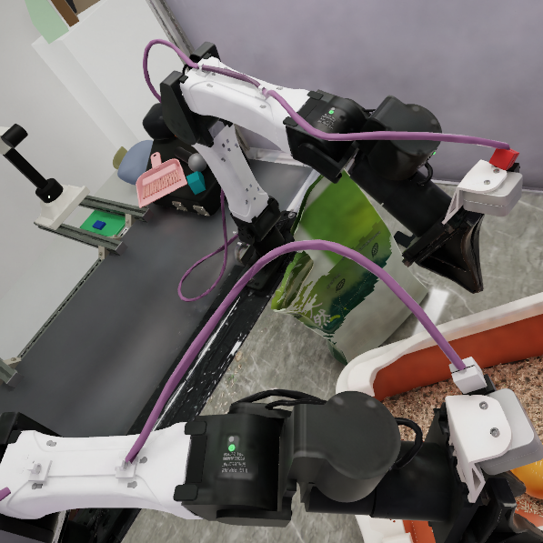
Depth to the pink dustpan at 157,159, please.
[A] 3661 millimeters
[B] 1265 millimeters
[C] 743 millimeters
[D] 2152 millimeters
B
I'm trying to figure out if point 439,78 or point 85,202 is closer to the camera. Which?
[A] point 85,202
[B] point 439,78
B
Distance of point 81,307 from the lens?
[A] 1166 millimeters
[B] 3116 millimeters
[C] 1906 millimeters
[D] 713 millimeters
A
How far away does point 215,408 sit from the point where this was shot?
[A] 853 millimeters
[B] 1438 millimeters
A
